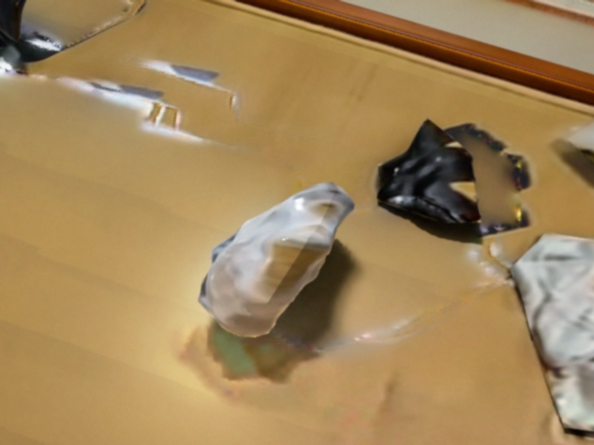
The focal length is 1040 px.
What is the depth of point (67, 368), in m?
1.109
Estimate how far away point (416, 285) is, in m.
1.199
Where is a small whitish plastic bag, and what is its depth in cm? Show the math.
Pixel: (279, 244)
Edge pixels: (215, 319), (333, 182)
Apparent span = sqrt((333 - 215)^2 + (319 - 182)^2) = 181 px
Real span ≈ 19.8 cm
Depth = focal length * real span / apparent span = 1040 * 19.8 / 181 = 113.8 cm
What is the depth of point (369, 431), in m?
1.099
